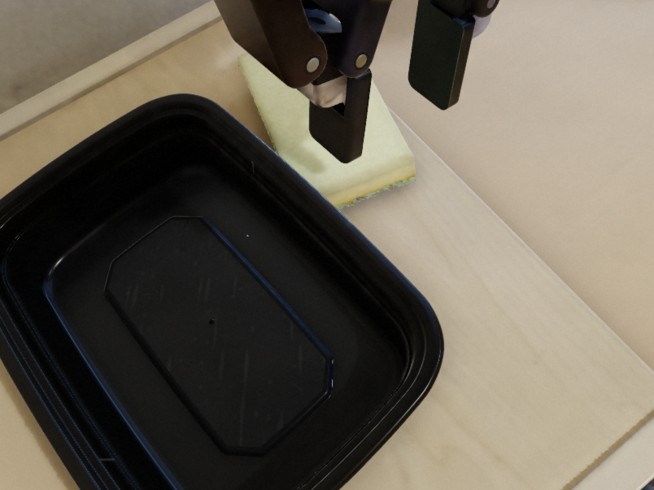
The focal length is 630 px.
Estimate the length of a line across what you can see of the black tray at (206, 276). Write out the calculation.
Actual size ≈ 15.2 cm
Edges: (48, 440), (345, 217)
Size in pixels = √((345 - 48)² + (440 - 217)²) = 371 px
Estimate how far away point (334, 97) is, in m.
0.191
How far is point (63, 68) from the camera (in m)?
0.511
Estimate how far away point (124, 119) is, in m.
0.336
